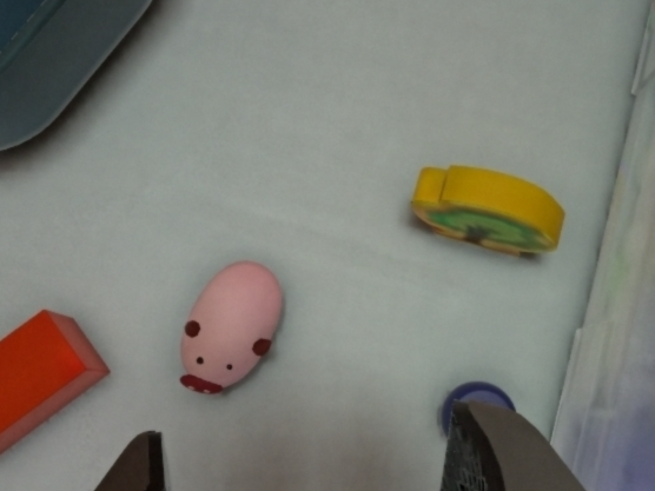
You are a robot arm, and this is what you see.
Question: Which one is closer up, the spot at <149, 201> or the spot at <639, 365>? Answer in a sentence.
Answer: The spot at <639, 365> is nearer the lens.

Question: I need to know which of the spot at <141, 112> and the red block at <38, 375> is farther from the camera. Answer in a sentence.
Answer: The spot at <141, 112> is farther.

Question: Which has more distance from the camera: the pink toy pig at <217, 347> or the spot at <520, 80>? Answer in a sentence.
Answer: The spot at <520, 80> is the farther one.

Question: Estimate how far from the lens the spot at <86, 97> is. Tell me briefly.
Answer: 31.2 cm or so.

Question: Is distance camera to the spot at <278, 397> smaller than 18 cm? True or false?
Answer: false

